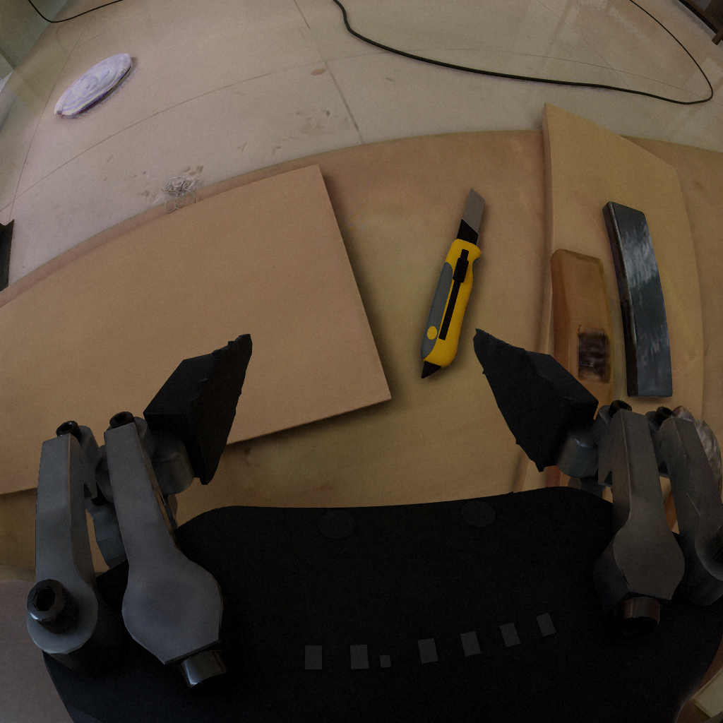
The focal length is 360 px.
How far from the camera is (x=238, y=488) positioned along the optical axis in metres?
0.299

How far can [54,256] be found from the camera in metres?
0.355

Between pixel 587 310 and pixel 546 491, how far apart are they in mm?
302

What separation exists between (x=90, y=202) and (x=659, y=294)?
729mm

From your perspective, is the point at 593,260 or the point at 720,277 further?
the point at 720,277

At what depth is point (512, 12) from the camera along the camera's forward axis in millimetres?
459

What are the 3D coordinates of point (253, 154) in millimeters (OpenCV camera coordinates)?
(-131, -253, 373)

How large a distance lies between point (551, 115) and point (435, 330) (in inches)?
14.38

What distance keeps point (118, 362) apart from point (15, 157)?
648mm

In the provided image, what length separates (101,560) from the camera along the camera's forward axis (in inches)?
11.06

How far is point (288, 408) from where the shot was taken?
29.3cm

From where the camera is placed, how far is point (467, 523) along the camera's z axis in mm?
43

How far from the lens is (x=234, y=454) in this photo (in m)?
0.304

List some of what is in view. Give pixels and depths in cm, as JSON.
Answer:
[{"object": "dark rectangular block", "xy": [629, 265], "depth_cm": 29.7}, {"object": "cable", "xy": [373, 42], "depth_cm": 41.1}]

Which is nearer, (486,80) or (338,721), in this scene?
(338,721)

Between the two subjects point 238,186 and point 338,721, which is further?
point 238,186

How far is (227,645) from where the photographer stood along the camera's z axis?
2.5 cm

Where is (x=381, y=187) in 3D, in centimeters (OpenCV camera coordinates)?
(2.1, -18.5, 35.0)
